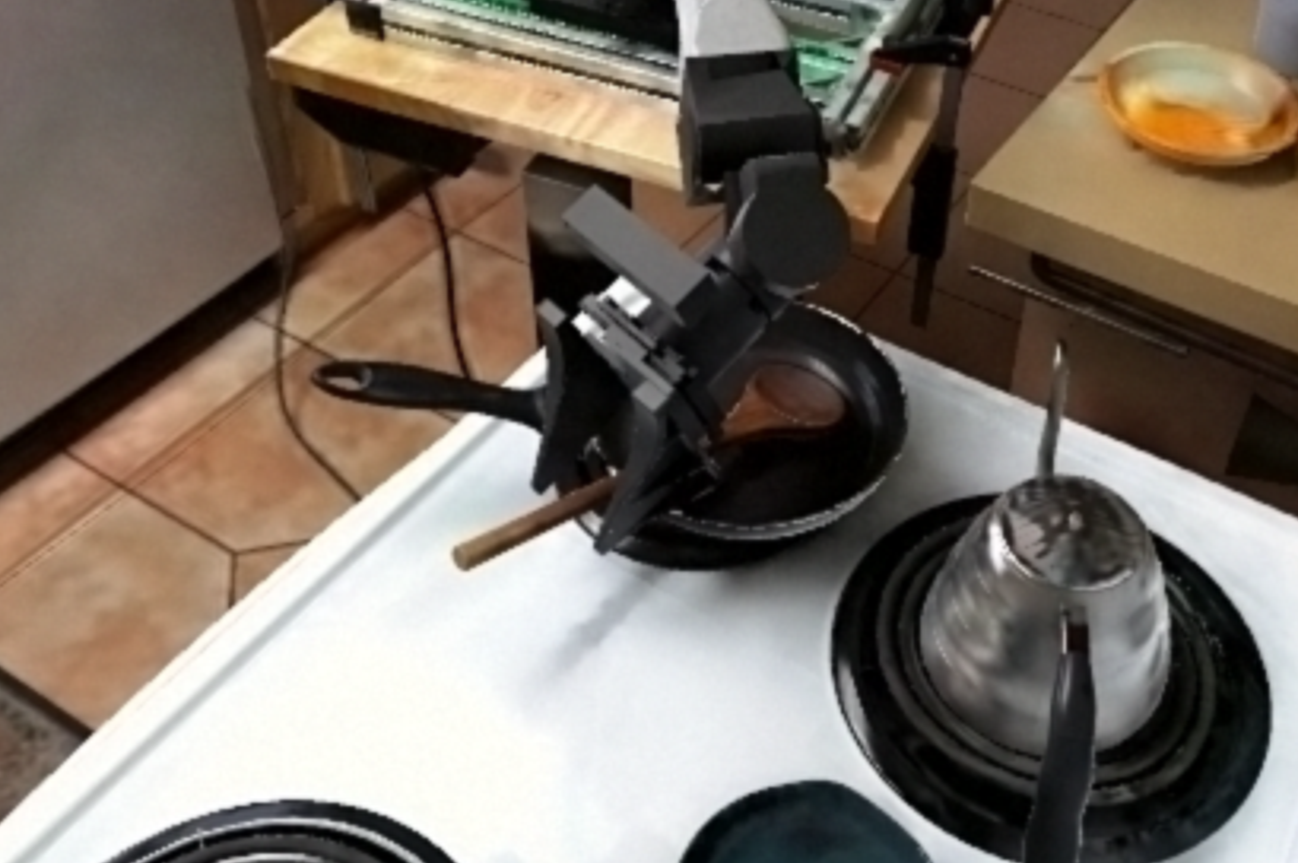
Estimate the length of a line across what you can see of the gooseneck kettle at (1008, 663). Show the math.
Physical size ≈ 12.7 cm
Endpoints: (920, 622), (1140, 726)
Size in pixels = √((1140 − 920)² + (726 − 622)²) = 243 px
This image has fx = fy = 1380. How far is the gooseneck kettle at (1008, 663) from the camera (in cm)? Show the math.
Distance from the camera = focal length × physical size / size in pixels = 1380 × 12.7 / 243 = 72.1 cm
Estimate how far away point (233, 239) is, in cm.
215.9
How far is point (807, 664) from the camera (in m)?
0.776
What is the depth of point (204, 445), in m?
2.052
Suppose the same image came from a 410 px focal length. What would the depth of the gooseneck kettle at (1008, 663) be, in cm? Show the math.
Distance from the camera = focal length × physical size / size in pixels = 410 × 12.7 / 243 = 21.4 cm
